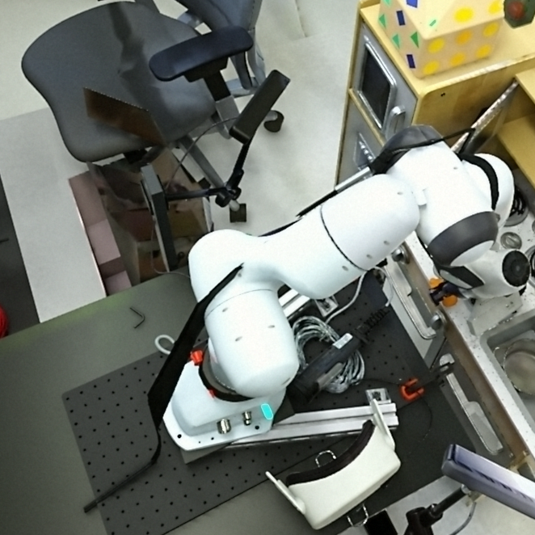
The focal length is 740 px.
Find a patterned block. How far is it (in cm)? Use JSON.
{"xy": [455, 19], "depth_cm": 138.4}
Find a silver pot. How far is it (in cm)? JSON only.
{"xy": [525, 369], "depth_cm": 168.3}
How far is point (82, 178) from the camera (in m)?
2.136
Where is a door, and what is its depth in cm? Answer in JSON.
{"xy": [379, 87], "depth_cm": 160.8}
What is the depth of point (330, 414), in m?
1.328
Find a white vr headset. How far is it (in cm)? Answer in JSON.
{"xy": [361, 463], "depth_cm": 118.3}
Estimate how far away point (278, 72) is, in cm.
135.9
